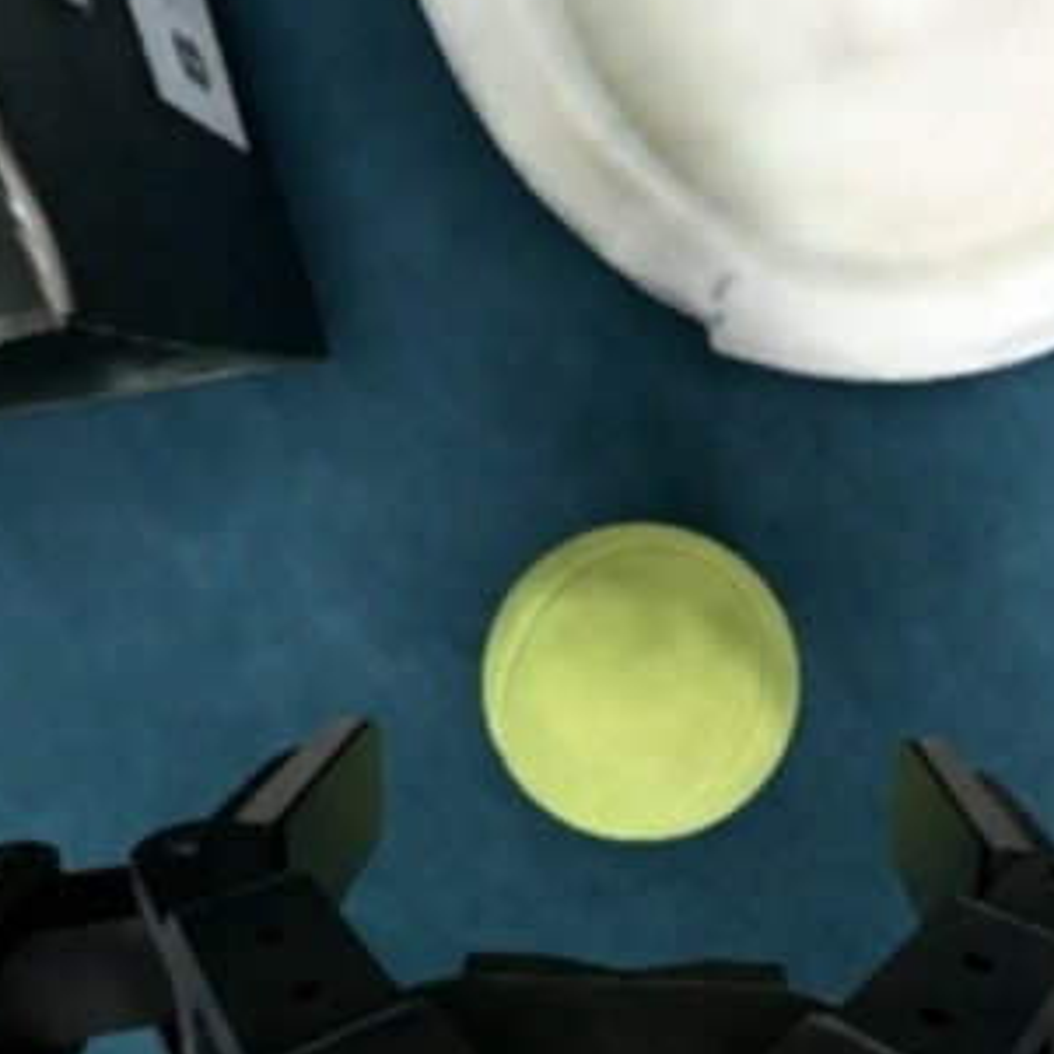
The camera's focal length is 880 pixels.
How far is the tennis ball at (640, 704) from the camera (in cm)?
17.1
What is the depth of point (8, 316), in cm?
11.1
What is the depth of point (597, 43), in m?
0.184
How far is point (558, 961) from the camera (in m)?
0.085
